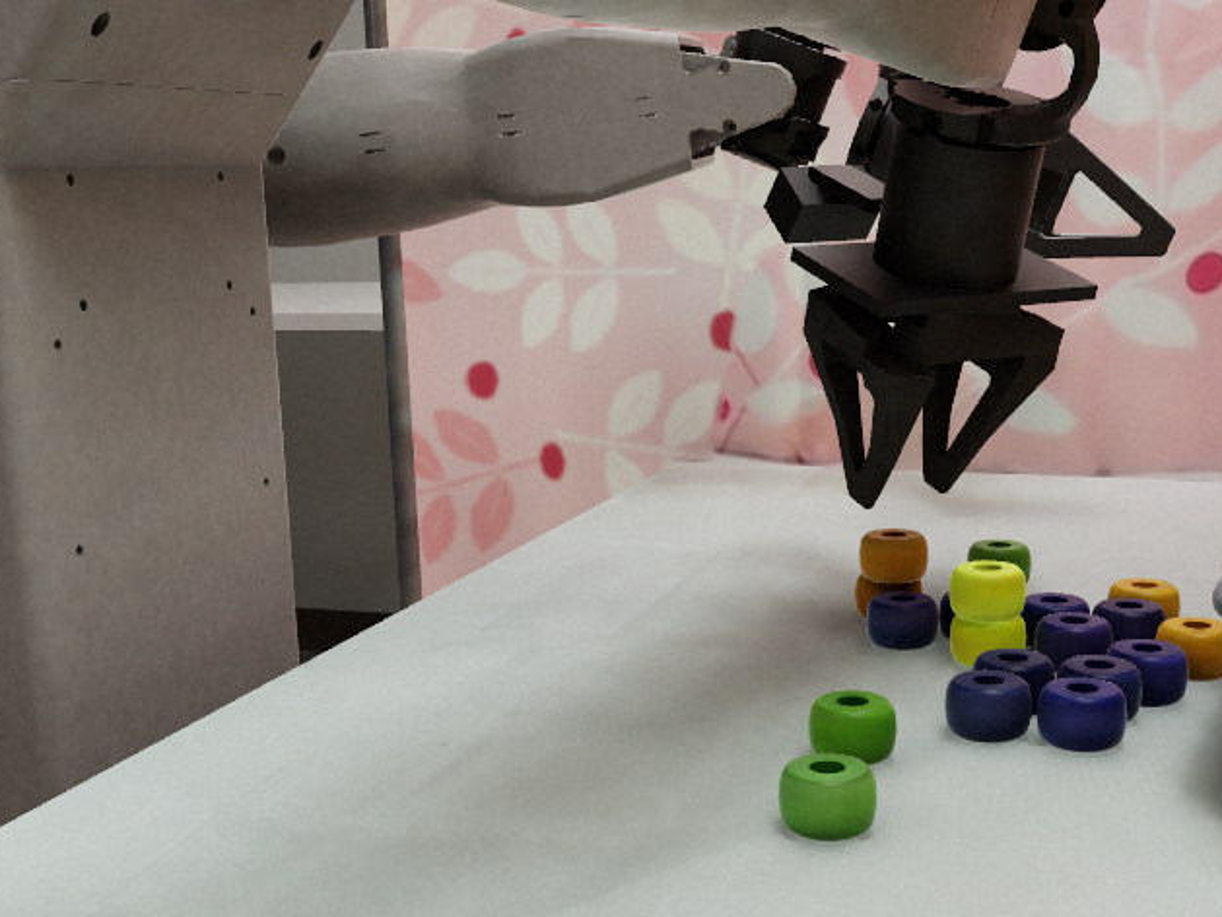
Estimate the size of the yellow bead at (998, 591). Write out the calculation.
Real size ≈ 2.8 cm
Opposite edges: (950, 591), (1025, 591)
Size in pixels = 1025 - 950 = 75 px
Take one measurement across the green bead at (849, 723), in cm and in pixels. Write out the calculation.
Real size ≈ 2.9 cm
Opposite edges: (808, 715), (897, 734)
Size in pixels = √((897 - 808)² + (734 - 715)²) = 91 px
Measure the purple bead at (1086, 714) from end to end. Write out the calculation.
Real size ≈ 2.8 cm
Opposite edges: (1037, 714), (1126, 714)
Size in pixels = 1126 - 1037 = 89 px
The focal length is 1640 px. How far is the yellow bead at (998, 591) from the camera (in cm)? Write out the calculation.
Depth = focal length · real size / size in pixels = 1640 · 2.8 / 75 = 61.2 cm
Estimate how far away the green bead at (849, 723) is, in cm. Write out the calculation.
Depth = focal length · real size / size in pixels = 1640 · 2.9 / 91 = 52.3 cm
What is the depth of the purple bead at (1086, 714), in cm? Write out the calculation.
Depth = focal length · real size / size in pixels = 1640 · 2.8 / 89 = 51.6 cm
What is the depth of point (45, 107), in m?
0.558
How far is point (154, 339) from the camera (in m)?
0.650
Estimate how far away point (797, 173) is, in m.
0.709
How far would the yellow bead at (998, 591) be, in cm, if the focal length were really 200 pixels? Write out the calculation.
Depth = focal length · real size / size in pixels = 200 · 2.8 / 75 = 7.5 cm
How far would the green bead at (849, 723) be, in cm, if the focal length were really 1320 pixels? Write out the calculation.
Depth = focal length · real size / size in pixels = 1320 · 2.9 / 91 = 42.1 cm
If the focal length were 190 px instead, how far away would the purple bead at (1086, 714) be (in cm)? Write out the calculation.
Depth = focal length · real size / size in pixels = 190 · 2.8 / 89 = 6.0 cm
